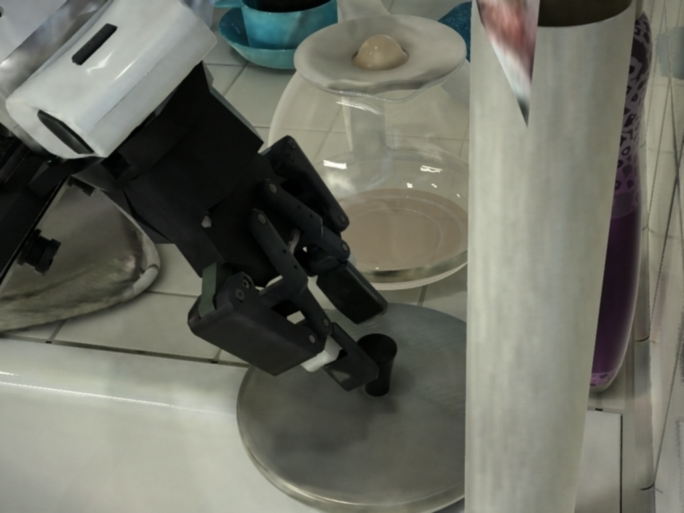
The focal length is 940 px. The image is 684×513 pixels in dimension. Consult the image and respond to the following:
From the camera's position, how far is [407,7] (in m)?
0.973

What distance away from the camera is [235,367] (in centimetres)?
55.9

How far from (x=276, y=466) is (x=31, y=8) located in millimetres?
246

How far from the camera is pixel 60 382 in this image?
56.5 centimetres

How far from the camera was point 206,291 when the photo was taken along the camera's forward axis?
0.416 metres

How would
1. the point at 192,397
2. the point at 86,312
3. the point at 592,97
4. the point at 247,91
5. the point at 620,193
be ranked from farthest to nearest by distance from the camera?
the point at 247,91 > the point at 86,312 > the point at 192,397 > the point at 620,193 > the point at 592,97

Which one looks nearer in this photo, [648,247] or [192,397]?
[192,397]

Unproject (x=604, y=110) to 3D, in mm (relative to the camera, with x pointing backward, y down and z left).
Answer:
(-260, -40, -72)

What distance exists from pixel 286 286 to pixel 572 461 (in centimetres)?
15.8

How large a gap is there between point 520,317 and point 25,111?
0.693ft

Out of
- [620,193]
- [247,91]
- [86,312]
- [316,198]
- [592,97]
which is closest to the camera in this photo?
[592,97]

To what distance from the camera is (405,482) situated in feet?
1.508

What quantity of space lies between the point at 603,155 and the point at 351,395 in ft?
0.880

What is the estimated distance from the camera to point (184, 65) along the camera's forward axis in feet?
1.140

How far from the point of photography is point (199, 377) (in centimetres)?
55.4

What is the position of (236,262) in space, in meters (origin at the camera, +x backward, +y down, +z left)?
(-0.425, 0.003, 0.047)

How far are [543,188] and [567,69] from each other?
38 mm

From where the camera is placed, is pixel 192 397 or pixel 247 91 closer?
pixel 192 397

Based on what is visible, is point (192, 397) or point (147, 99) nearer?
point (147, 99)

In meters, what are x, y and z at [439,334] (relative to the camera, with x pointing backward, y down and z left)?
(-0.542, 0.045, -0.056)

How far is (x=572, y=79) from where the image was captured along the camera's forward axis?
0.820 feet

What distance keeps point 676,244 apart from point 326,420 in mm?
197

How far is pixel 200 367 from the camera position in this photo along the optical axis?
1.840ft
